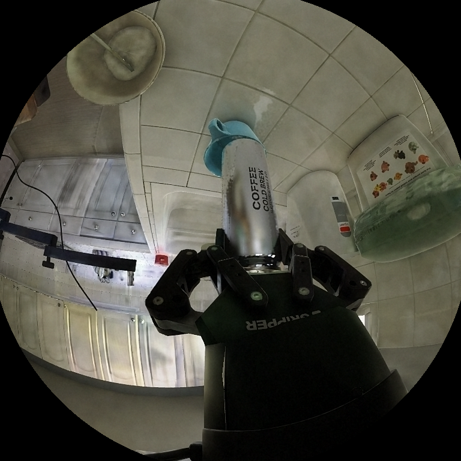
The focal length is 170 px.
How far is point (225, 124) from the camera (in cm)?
22.6
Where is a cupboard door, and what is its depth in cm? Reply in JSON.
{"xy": [118, 343], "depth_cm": 92.9}
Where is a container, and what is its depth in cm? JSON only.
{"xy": [399, 206], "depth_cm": 15.6}
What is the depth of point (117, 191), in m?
1.099
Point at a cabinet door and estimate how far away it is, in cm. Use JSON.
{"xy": [71, 193], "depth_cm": 91.3}
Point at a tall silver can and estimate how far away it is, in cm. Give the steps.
Pixel: (251, 171)
Opposite edges: (221, 209), (274, 203)
Size in the image = √((274 - 221)² + (209 - 203)²) = 53 px
Real size ≈ 5.3 cm
Distance from the camera = focal length × real size / size in the image = 170 × 5.3 / 53 = 17.0 cm
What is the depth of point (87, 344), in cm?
79.3
